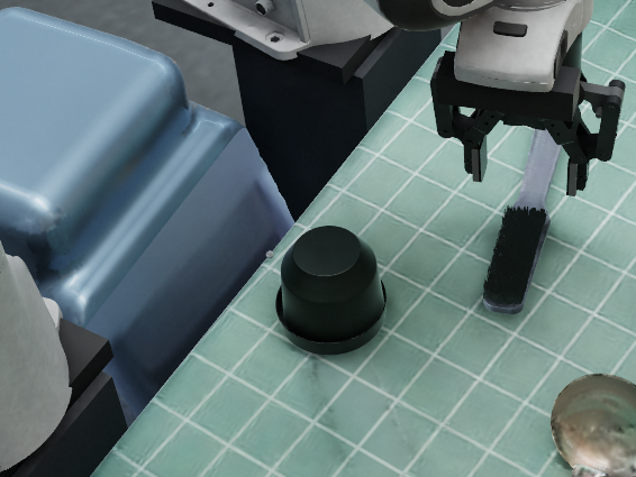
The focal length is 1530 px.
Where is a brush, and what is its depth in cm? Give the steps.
Location: (503, 285)
Opposite edges: (504, 215), (549, 230)
Size in the image = √((549 - 504)² + (230 - 215)²) = 47 px
Actual size ≈ 3.7 cm
Depth = focal length · actual size / size in the image = 1530 · 3.7 / 47 = 120.4 cm
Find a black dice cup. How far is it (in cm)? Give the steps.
Location: (319, 287)
Opposite edges: (327, 225), (336, 342)
Size in the image = √((336 - 327)² + (342 - 225)²) = 117 px
Actual size ≈ 8.5 cm
Depth = focal length · actual size / size in the image = 1530 · 8.5 / 117 = 111.2 cm
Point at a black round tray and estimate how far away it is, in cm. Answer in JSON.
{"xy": [347, 344], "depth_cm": 111.6}
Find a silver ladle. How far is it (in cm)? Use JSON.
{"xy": [603, 415], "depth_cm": 105.1}
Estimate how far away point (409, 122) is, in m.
1.293
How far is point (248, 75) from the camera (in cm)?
141.9
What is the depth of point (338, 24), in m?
1.332
